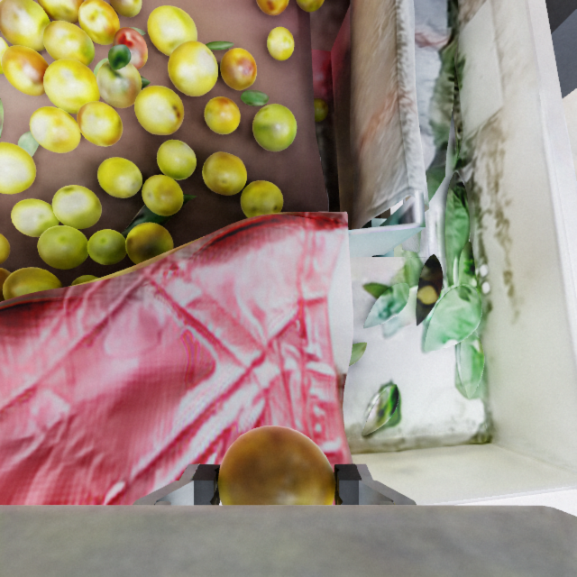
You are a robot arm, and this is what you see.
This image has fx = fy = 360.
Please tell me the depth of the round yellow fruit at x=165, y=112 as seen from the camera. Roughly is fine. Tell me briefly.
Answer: Its depth is about 30 cm.
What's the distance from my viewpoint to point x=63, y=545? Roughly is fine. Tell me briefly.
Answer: 10 cm, roughly.
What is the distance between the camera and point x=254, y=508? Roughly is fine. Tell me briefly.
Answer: Point x=254, y=508 sits about 12 cm away.
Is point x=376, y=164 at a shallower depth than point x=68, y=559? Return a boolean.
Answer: False
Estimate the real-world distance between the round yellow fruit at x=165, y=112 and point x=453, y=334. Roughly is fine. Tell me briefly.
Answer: Estimated: 34 cm.
